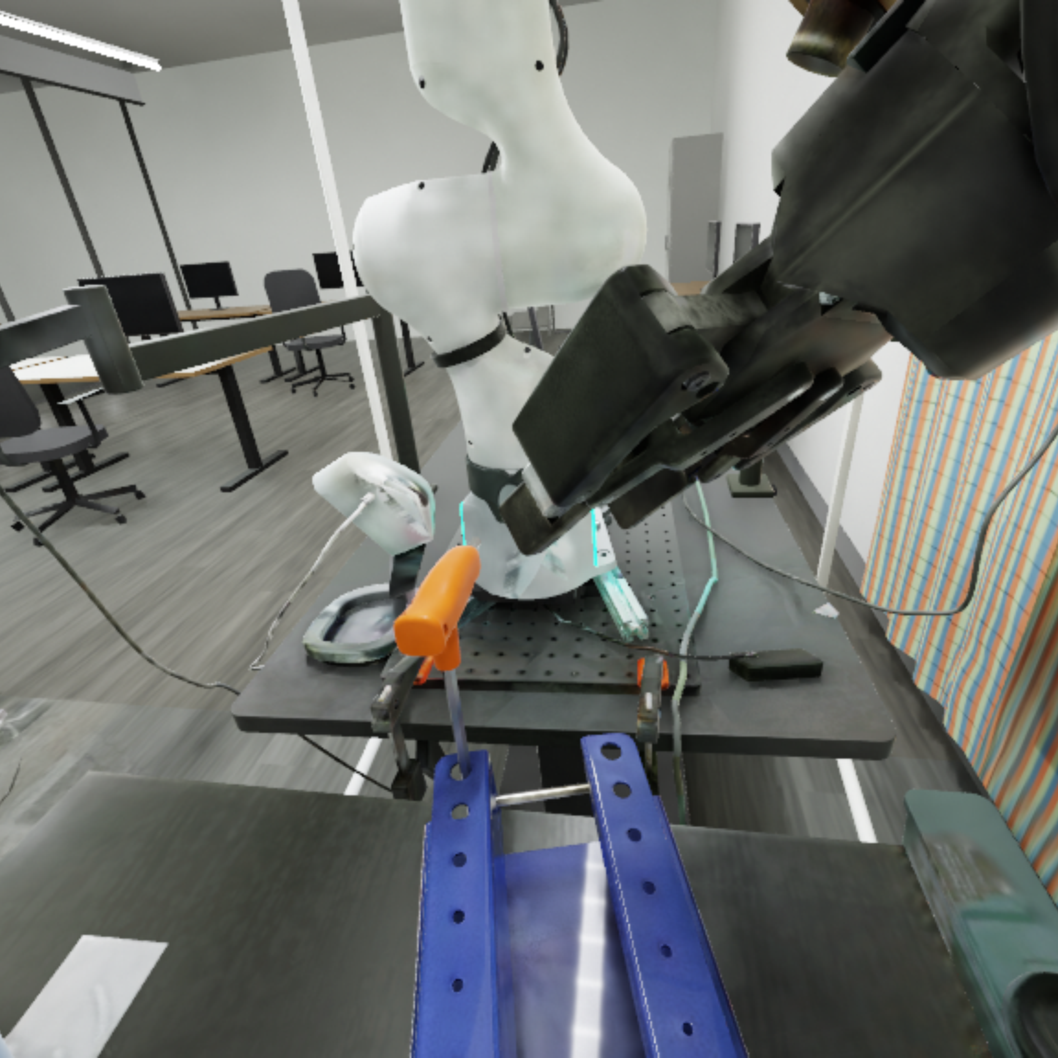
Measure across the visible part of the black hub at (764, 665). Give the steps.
True size ≈ 8.0 cm
Endpoints: (729, 667), (822, 662)
Apparent size = √((822 - 729)² + (667 - 662)²) = 93 px
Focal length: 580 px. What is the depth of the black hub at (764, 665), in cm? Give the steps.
Depth = focal length × true size / apparent size = 580 × 8.0 / 93 = 49.9 cm
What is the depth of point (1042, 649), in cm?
104.4
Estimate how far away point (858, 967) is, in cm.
25.6
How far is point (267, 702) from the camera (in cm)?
56.8
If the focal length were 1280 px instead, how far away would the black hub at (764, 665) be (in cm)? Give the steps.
Depth = focal length × true size / apparent size = 1280 × 8.0 / 93 = 110.1 cm
